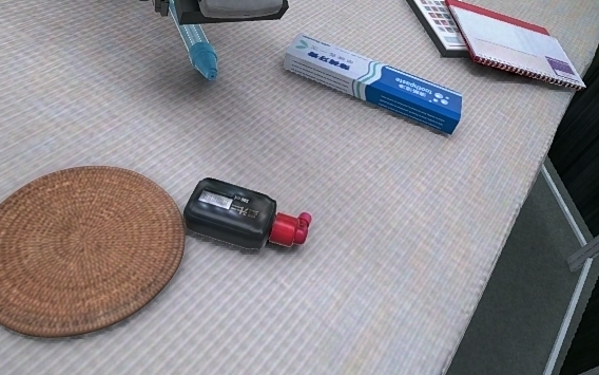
Can you see whether the spot at pixel (536, 125) or the small black bottle @ (228, 220) is farther from the camera?

spot at pixel (536, 125)

How far back from the lens is the brown round woven coaster @ (68, 268)? Measure in inches.

13.8

How much distance separates the camera from the spot at pixel (351, 13)? Measure in inches.

27.0

The spot at pixel (211, 148) — depth? Measure in inches.

18.3

Could you tell me how far apart the small black bottle @ (228, 220) and the spot at pixel (472, 119) really are? Measure in inches.

14.7

Could you tell me how far apart the brown round woven coaster @ (68, 268) and the spot at pixel (211, 148) really are? Measure in inches.

7.0

